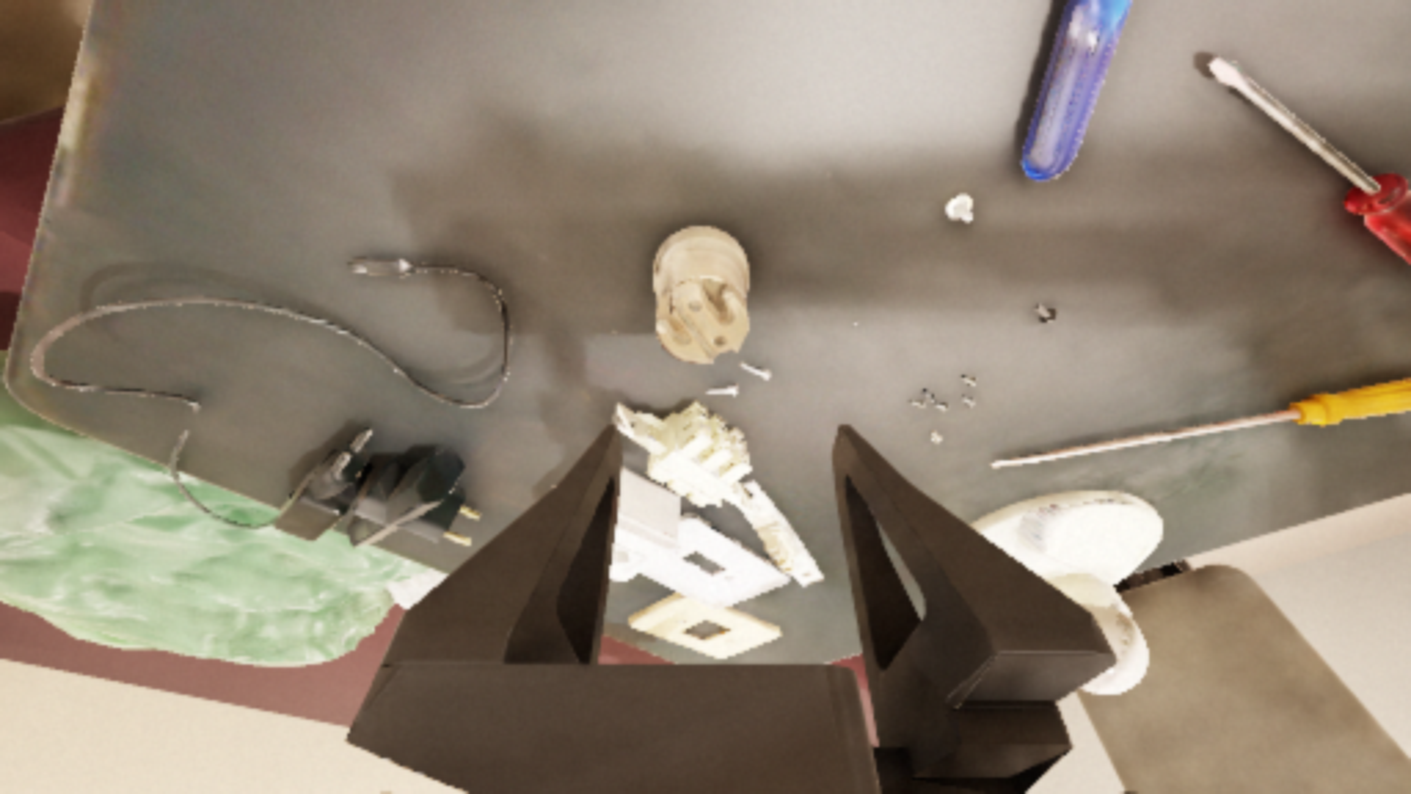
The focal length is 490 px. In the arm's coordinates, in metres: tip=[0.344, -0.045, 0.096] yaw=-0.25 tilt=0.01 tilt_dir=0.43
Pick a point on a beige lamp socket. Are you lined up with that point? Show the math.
Beige lamp socket: at (720, 277)
Spot straight below the gripper: (722, 338)
Offset right in the image ~ -0.001 m
Offset up in the image ~ 0.020 m
Image right, in the arm's axes = (cos(yaw), sin(yaw)) = (cos(-0.25), sin(-0.25)) = (0.969, -0.247)
Image up, in the arm's axes = (-sin(yaw), cos(yaw)) = (0.247, 0.969)
Move = offset right * image right + offset up * image up = -0.001 * (0.969, -0.247) + 0.020 * (0.247, 0.969) = (0.004, 0.020) m
Target = tip + move = (0.344, -0.045) + (0.004, 0.020) = (0.348, -0.025) m
Length of the move = sqrt(0.004**2 + 0.020**2) = 0.02040 m
Lined up (within 0.02 m)? 0.02040 >= 0.02, so no
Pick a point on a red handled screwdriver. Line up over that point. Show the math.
Red handled screwdriver: at (1368, 199)
Spot straight below the gripper: (722, 338)
Offset right in the image ~ 0.245 m
Offset up in the image ~ 0.037 m
Image right, in the arm's axes = (cos(yaw), sin(yaw)) = (cos(-0.25), sin(-0.25)) = (0.969, -0.247)
Image up, in the arm's axes = (-sin(yaw), cos(yaw)) = (0.247, 0.969)
Move = offset right * image right + offset up * image up = 0.245 * (0.969, -0.247) + 0.037 * (0.247, 0.969) = (0.247, -0.025) m
Target = tip + move = (0.344, -0.045) + (0.247, -0.025) = (0.591, -0.070) m
Length of the move = sqrt(0.247**2 + (-0.025)**2) = 0.248 m
Lined up to begin with (within 0.02 m)? 0.248 >= 0.02, so no
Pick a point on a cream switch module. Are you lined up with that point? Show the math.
Cream switch module: at (712, 459)
Spot straight below the gripper: (722, 338)
Offset right in the image ~ -0.003 m
Offset up in the image ~ -0.088 m
Image right, in the arm's axes = (cos(yaw), sin(yaw)) = (cos(-0.25), sin(-0.25)) = (0.969, -0.247)
Image up, in the arm's axes = (-sin(yaw), cos(yaw)) = (0.247, 0.969)
Move = offset right * image right + offset up * image up = -0.003 * (0.969, -0.247) + (-0.088) * (0.247, 0.969) = (-0.025, -0.085) m
Target = tip + move = (0.344, -0.045) + (-0.025, -0.085) = (0.319, -0.130) m
Length of the move = sqrt((-0.025)**2 + (-0.085)**2) = 0.089 m
Lined up (within 0.02 m)? 0.089 >= 0.02, so no
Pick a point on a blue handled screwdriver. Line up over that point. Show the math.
Blue handled screwdriver: at (1089, 62)
Spot straight below the gripper: (722, 338)
Offset right in the image ~ 0.111 m
Offset up in the image ~ 0.082 m
Image right, in the arm's axes = (cos(yaw), sin(yaw)) = (cos(-0.25), sin(-0.25)) = (0.969, -0.247)
Image up, in the arm's axes = (-sin(yaw), cos(yaw)) = (0.247, 0.969)
Move = offset right * image right + offset up * image up = 0.111 * (0.969, -0.247) + 0.082 * (0.247, 0.969) = (0.128, 0.052) m
Target = tip + move = (0.344, -0.045) + (0.128, 0.052) = (0.472, 0.007) m
Length of the move = sqrt(0.128**2 + 0.052**2) = 0.138 m
Lined up to begin with (within 0.02 m)? 0.138 >= 0.02, so no
